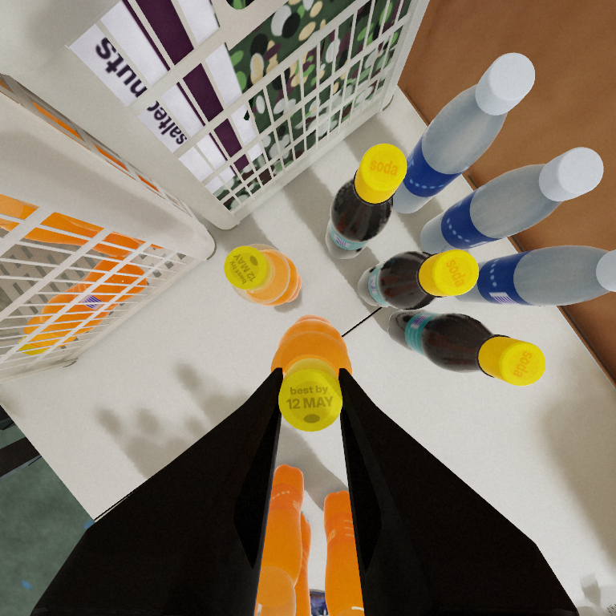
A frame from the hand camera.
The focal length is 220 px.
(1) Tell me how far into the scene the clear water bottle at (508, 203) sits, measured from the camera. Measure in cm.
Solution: I'd say 17.1 centimetres.
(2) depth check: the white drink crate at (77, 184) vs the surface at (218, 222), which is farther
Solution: That's the surface at (218, 222).
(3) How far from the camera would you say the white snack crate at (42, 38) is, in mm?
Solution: 86 millimetres or so.
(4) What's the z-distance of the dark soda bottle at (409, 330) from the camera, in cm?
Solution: Somewhere near 23.5 centimetres.
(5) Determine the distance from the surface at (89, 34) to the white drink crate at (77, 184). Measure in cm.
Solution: 7.1 centimetres or so.
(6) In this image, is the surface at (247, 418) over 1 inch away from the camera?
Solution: Yes.
